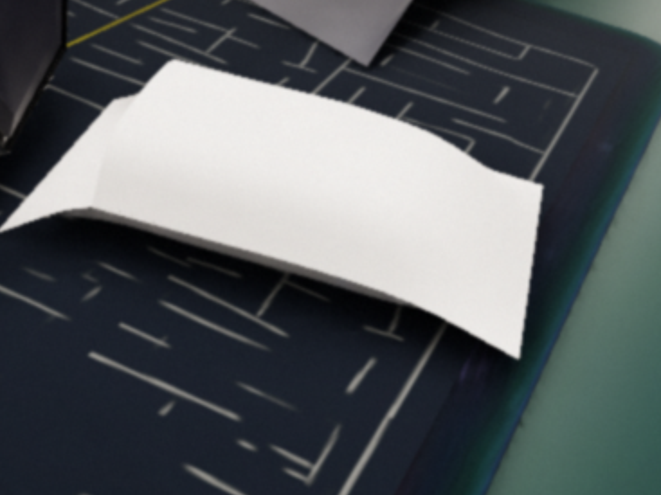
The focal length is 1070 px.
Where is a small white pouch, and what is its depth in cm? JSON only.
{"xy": [447, 213], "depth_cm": 27.4}
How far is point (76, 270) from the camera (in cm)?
27.3
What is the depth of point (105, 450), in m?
0.227
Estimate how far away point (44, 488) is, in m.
0.217
